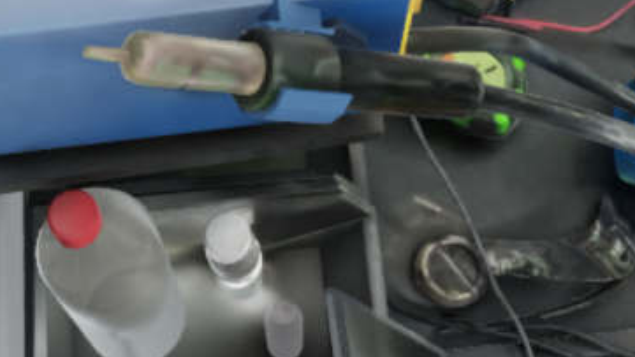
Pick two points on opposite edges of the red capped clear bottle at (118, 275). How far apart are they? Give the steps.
True size ≈ 7.5 cm
Endpoints: (69, 314), (163, 242)
Apparent size = √((163 - 69)² + (314 - 242)²) = 118 px
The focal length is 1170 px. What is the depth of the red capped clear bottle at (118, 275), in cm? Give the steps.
Distance from the camera = focal length × true size / apparent size = 1170 × 7.5 / 118 = 74.4 cm
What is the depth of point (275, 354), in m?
0.842
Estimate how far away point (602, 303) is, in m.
0.859
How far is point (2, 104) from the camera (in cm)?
61.3
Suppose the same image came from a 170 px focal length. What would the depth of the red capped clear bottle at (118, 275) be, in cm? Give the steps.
Distance from the camera = focal length × true size / apparent size = 170 × 7.5 / 118 = 10.8 cm
